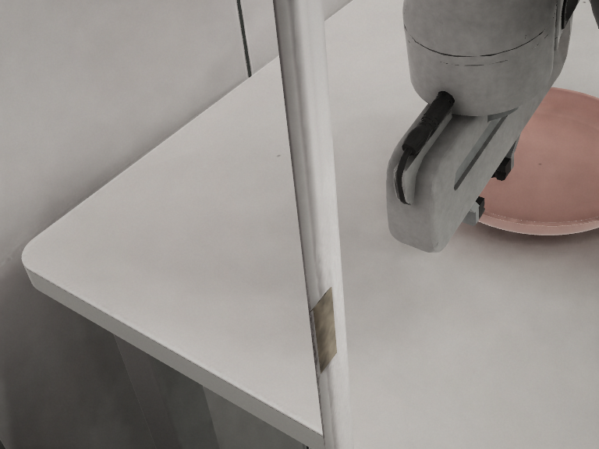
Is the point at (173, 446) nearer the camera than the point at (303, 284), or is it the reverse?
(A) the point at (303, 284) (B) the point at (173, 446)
(A)
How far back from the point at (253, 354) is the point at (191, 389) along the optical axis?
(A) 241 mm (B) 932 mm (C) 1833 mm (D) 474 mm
(A)
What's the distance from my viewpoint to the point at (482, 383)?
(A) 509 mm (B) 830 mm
(A)
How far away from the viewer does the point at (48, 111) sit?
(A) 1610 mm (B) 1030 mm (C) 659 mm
(C)
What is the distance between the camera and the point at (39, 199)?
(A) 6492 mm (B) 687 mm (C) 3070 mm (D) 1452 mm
(B)
